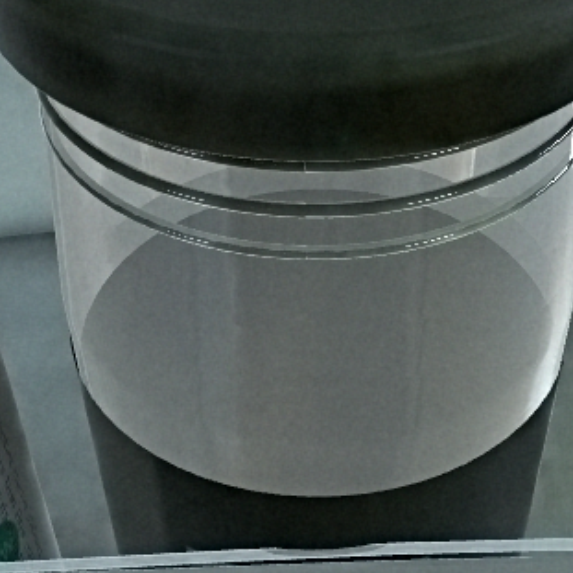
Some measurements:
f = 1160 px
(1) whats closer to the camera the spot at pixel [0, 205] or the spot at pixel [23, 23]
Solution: The spot at pixel [23, 23]
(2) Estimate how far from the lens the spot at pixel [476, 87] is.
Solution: Approximately 3.9 in
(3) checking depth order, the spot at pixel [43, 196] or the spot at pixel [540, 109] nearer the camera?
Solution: The spot at pixel [540, 109]
